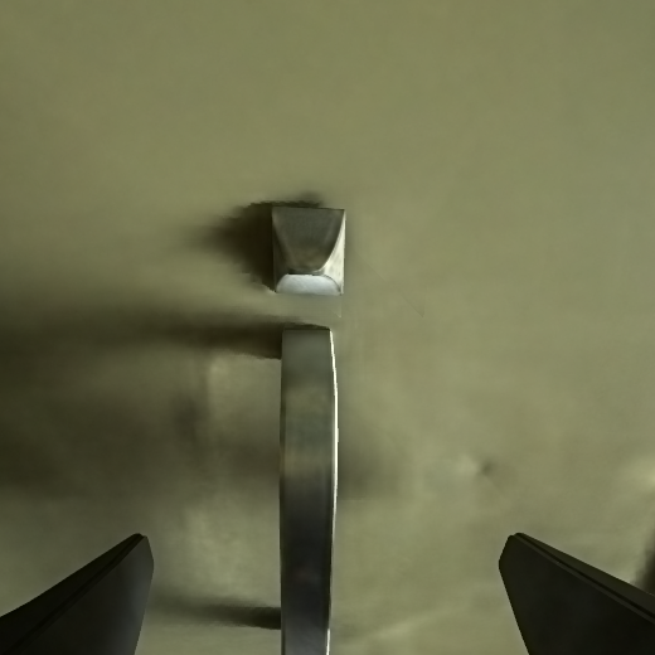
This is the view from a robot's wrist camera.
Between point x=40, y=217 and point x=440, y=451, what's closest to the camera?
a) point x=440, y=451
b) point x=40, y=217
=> b
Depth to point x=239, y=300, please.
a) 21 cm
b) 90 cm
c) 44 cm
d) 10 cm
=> d
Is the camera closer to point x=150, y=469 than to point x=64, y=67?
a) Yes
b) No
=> b
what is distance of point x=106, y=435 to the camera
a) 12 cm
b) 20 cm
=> a
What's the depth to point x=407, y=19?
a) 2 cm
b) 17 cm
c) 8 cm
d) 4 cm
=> c
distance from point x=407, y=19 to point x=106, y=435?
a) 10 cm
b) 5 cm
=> a
